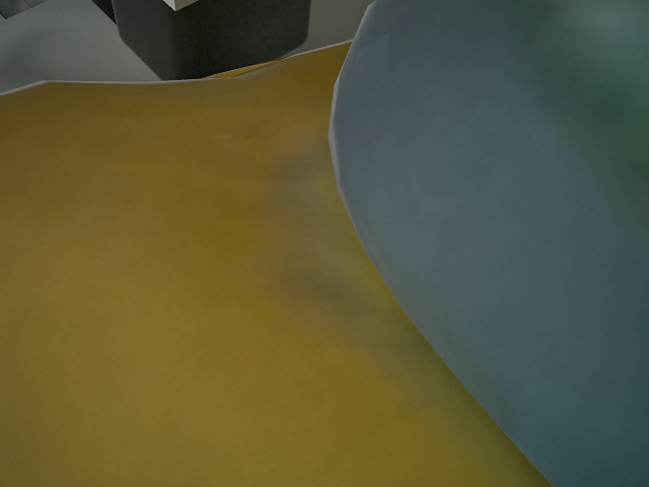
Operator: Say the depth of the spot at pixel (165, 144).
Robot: 0.140 metres
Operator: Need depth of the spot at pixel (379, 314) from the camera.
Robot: 0.126 metres
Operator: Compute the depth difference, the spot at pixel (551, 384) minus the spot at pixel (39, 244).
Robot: -0.032 metres
